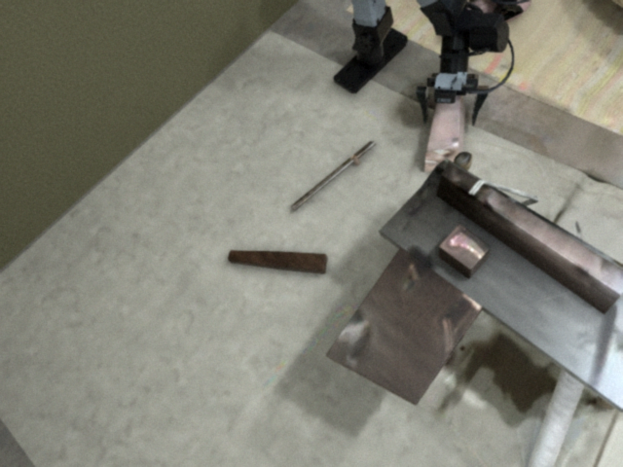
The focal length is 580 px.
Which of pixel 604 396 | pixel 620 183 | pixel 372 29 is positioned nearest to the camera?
pixel 604 396

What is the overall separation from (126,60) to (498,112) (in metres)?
0.821

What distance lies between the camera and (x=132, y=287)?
49.29 inches

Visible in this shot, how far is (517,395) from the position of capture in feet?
3.338

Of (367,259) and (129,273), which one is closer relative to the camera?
(367,259)

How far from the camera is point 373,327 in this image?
0.873 meters

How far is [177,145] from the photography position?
139.4cm

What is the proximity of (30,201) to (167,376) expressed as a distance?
1.670 feet

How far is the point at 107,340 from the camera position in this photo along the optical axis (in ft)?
3.970

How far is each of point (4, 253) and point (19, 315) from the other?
15.4 centimetres

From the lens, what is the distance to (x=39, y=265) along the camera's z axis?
1322 millimetres

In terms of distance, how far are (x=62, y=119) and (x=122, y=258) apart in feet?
1.057

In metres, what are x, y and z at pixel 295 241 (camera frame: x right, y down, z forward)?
(-0.034, 0.018, 1.226)

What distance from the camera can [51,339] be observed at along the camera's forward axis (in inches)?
48.64

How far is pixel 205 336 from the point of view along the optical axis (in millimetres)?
1173

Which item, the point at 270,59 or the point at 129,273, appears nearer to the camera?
the point at 129,273

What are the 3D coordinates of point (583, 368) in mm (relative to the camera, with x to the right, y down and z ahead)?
(375, 186, 794)
